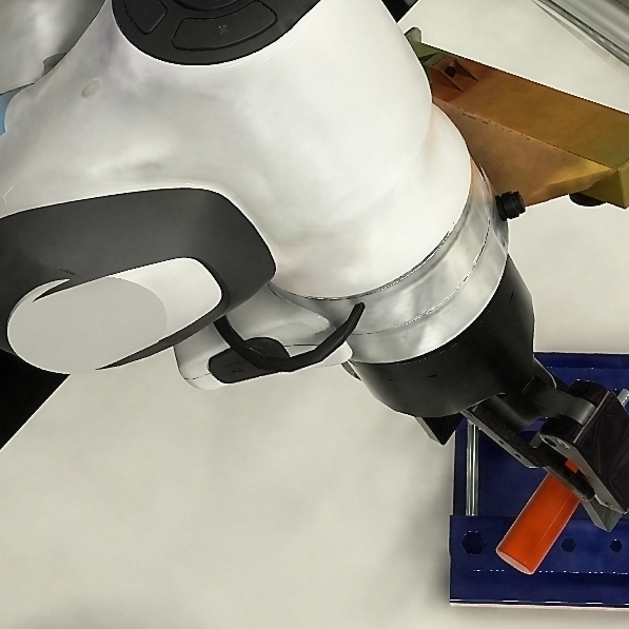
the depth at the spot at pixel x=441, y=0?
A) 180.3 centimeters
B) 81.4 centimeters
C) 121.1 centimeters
C

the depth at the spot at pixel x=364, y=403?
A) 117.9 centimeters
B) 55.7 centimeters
A

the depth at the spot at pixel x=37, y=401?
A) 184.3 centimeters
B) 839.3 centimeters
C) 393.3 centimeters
A

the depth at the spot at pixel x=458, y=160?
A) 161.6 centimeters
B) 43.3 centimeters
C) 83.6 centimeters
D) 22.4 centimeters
C

